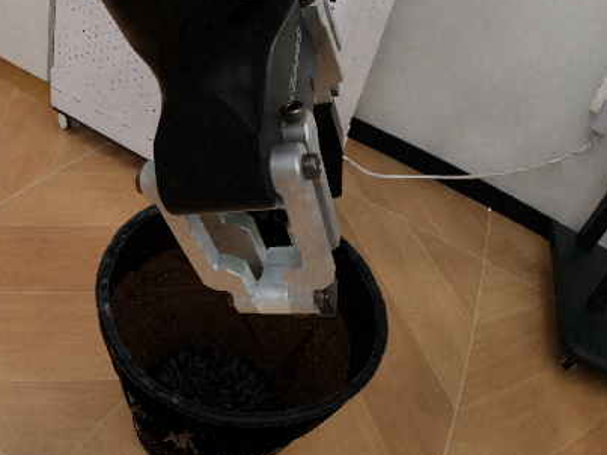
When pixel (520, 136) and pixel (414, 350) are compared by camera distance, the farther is pixel (520, 136).
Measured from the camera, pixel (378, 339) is 35 centimeters away.
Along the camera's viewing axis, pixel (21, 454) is 39 centimeters out.
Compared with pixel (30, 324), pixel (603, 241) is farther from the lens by 50 centimeters.
